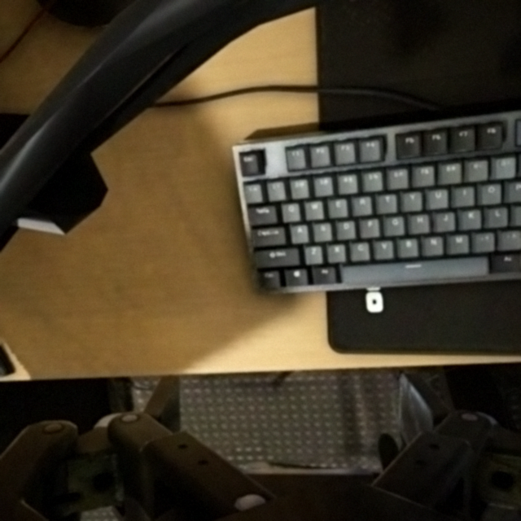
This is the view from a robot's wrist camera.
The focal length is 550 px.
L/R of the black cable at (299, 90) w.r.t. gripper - Right.
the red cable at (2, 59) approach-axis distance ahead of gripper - 30 cm.
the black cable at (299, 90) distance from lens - 45 cm.
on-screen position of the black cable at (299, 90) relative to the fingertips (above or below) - Above.
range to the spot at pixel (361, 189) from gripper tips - 27 cm.
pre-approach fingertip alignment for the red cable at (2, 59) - Left: 23 cm, up: 18 cm.
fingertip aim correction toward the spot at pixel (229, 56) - Left: 4 cm, up: 18 cm.
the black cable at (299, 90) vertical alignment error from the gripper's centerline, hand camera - Up: 15 cm.
